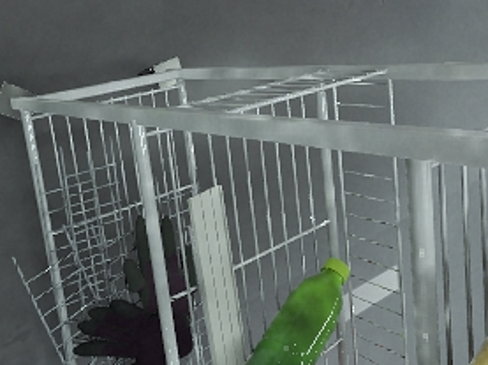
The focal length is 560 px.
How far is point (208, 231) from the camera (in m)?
0.546
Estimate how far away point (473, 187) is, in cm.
162.1
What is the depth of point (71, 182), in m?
0.859
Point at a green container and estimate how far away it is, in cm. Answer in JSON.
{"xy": [323, 302], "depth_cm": 59.7}
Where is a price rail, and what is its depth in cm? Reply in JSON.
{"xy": [207, 219], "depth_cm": 54.4}
